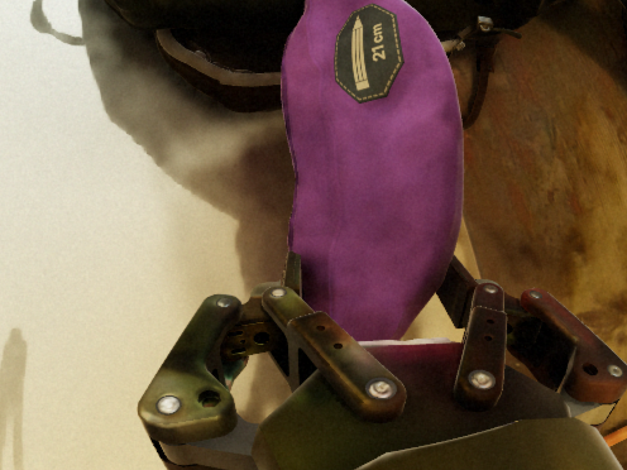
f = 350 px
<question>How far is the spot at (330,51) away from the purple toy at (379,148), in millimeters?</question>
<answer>~55 millimeters</answer>
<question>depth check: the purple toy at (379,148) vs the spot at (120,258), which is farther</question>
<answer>the spot at (120,258)</answer>
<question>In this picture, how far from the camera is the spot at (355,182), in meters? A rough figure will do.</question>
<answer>~0.13 meters</answer>
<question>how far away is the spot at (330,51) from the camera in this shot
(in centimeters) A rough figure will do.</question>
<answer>~14 centimeters</answer>
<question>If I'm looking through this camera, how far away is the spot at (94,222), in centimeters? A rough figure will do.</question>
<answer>~16 centimeters</answer>
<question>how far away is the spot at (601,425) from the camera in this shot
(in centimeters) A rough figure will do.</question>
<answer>~7 centimeters</answer>
